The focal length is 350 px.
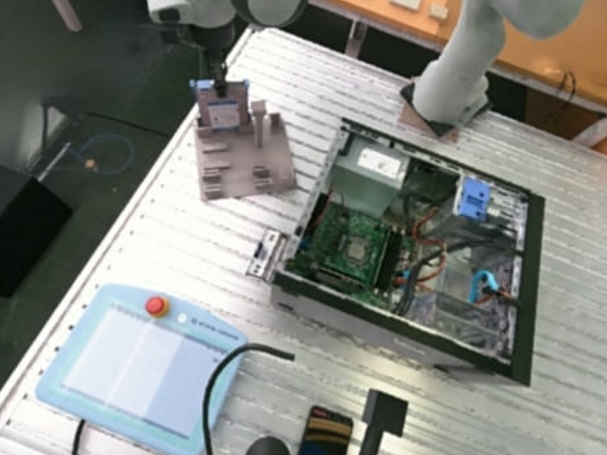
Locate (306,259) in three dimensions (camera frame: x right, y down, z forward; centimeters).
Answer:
(0.7, 6.1, 67.4)

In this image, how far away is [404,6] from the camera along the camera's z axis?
1.146 metres

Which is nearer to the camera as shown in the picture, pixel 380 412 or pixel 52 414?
pixel 380 412

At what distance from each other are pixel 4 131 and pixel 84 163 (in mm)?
398

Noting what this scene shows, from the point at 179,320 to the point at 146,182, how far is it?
0.329 m

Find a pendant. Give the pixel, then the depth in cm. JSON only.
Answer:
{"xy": [144, 336], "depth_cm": 62.7}

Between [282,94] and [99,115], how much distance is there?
1.207 metres

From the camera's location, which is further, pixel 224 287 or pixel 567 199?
pixel 567 199

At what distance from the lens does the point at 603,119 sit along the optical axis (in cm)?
118.3

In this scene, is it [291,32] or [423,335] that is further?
[291,32]

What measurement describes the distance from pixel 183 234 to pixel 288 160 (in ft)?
0.962

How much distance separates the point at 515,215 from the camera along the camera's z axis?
0.661m

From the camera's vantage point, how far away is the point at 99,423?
1.888ft

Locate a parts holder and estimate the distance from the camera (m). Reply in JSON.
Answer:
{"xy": [255, 152], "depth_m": 0.836}

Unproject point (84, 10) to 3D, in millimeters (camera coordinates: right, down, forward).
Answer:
(-1203, -1203, 1933)

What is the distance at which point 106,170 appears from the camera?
1.597 meters

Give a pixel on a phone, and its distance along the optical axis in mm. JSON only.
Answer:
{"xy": [320, 434], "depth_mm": 632}

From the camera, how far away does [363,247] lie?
0.750 meters

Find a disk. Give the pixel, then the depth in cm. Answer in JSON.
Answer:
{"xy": [223, 108], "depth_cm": 76.0}

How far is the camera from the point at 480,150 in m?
0.920

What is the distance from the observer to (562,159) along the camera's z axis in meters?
0.939
